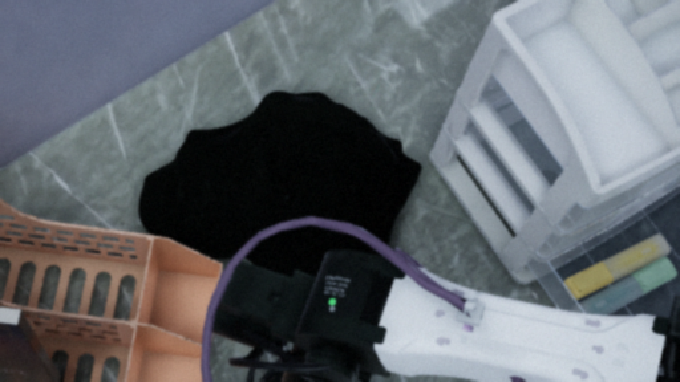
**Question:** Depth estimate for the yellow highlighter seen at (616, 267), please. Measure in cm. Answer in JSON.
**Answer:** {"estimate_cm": 102.3}

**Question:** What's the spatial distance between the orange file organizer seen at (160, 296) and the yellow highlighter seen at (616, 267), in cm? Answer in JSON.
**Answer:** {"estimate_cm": 44.8}

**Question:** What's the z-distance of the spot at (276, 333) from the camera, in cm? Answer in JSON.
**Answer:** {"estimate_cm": 74.5}

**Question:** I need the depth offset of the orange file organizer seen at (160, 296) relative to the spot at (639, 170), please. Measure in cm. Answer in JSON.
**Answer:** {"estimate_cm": 14.5}

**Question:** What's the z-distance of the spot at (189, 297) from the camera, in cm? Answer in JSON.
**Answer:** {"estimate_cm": 98.9}

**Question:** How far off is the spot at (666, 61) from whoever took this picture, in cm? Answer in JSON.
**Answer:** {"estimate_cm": 91.5}

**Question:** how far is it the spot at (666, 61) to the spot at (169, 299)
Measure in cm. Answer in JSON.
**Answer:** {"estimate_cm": 50.6}

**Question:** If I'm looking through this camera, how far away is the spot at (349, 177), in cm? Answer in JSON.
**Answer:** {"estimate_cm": 103.2}

